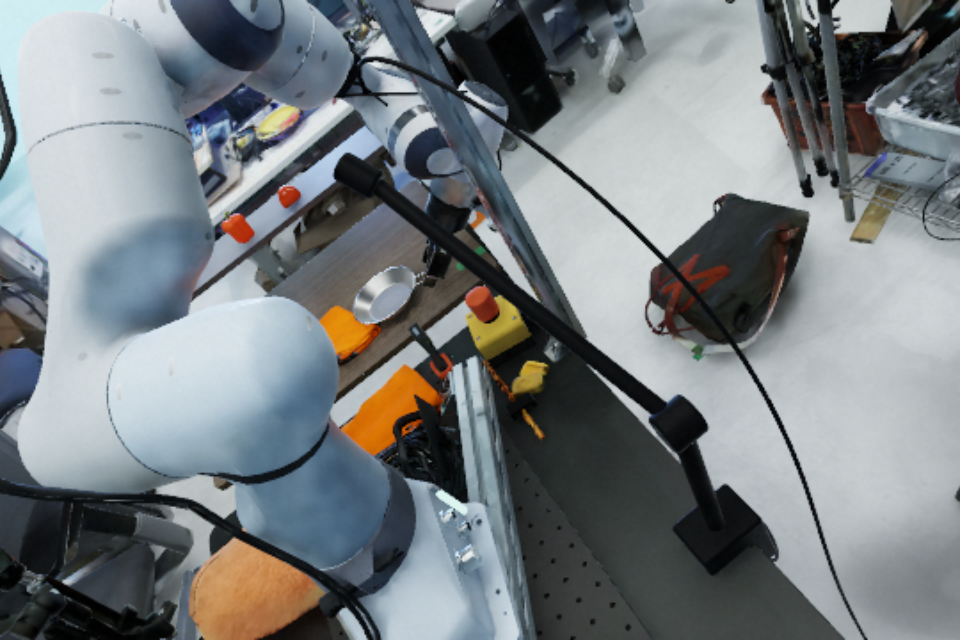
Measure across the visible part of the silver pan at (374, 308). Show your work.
Physical size ≈ 13.5 cm
Opposite edges: (359, 321), (410, 270)
Size in pixels = √((410 - 359)² + (321 - 270)²) = 72 px
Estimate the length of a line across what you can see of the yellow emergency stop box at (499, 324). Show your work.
Physical size ≈ 11.5 cm
Opposite edges: (476, 286), (518, 355)
Size in pixels = √((518 - 476)² + (355 - 286)²) = 81 px
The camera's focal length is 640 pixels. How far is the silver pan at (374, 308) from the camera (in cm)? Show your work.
Depth = focal length × physical size / size in pixels = 640 × 13.5 / 72 = 120.0 cm
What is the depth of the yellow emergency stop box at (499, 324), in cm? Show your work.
Depth = focal length × physical size / size in pixels = 640 × 11.5 / 81 = 90.9 cm
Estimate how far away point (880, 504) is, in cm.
126.0
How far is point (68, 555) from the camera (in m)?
1.14
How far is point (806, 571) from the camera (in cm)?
124.8
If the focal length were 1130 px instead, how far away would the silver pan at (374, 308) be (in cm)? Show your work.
Depth = focal length × physical size / size in pixels = 1130 × 13.5 / 72 = 211.9 cm
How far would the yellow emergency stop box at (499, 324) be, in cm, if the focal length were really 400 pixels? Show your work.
Depth = focal length × physical size / size in pixels = 400 × 11.5 / 81 = 56.8 cm
